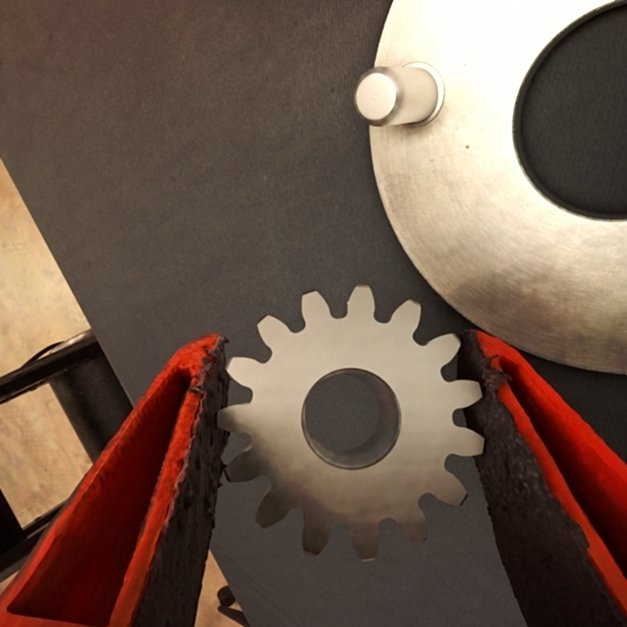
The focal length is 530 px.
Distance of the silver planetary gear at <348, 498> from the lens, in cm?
Approx. 8.1 centimetres
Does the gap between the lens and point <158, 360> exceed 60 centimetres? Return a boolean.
False
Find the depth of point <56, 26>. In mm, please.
Approx. 239 millimetres
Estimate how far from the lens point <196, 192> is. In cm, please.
Approx. 22.6 centimetres
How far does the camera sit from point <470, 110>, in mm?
Approx. 148 millimetres
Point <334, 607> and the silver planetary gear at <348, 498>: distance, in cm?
Approx. 22.5 centimetres
